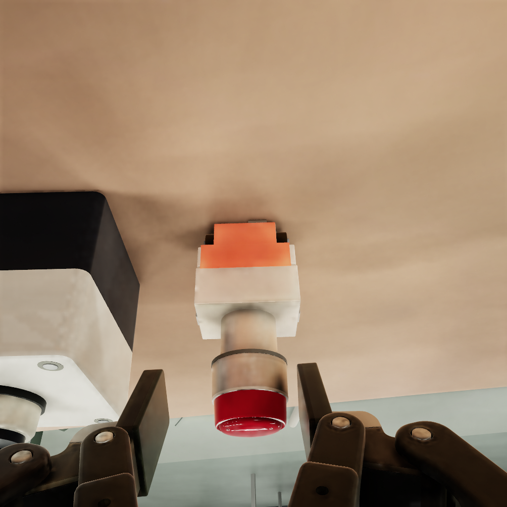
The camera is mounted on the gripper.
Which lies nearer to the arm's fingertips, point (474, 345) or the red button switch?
the red button switch
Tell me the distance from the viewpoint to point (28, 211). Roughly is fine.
approximately 6 inches
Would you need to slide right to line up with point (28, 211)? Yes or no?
no
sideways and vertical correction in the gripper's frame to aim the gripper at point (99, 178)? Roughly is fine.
2 inches left, 3 inches up
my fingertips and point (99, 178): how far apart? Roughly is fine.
approximately 4 inches
